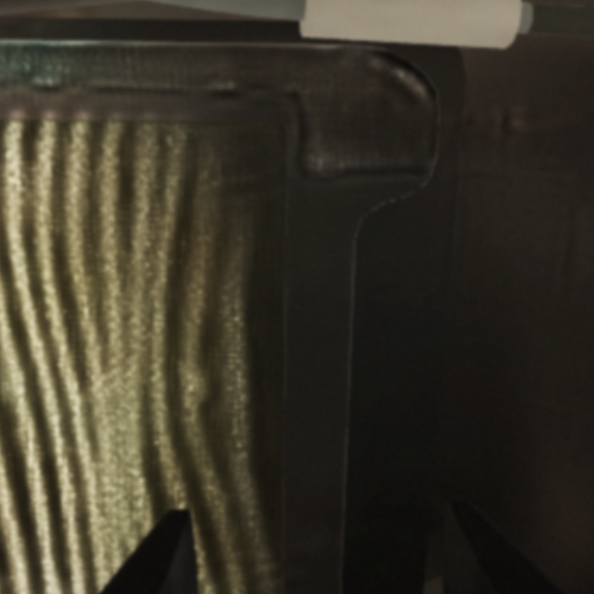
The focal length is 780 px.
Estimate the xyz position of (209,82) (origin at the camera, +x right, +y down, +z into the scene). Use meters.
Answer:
(-0.012, -0.029, 0.105)

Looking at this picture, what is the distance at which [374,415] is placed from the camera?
0.438ft

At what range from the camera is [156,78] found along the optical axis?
0.105 m

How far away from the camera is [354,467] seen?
137mm

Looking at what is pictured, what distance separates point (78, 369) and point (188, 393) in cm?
1.7

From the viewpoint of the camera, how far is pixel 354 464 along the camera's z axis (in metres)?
0.137

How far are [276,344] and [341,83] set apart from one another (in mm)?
39

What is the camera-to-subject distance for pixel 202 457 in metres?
0.126

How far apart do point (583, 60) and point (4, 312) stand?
0.301 ft

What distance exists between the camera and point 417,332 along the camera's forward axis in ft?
0.420

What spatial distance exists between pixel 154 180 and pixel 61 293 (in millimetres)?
22

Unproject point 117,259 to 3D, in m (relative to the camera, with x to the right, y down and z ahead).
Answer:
(-0.026, -0.005, 0.113)

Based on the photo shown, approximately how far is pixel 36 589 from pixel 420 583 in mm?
68

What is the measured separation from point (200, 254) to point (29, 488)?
1.94 inches

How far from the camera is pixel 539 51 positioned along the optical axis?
113 millimetres

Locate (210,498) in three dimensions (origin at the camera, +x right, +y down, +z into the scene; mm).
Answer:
(-14, 33, 128)

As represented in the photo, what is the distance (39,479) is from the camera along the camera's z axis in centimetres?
12.7

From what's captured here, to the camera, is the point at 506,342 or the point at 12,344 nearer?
the point at 12,344

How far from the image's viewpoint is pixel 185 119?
107 millimetres
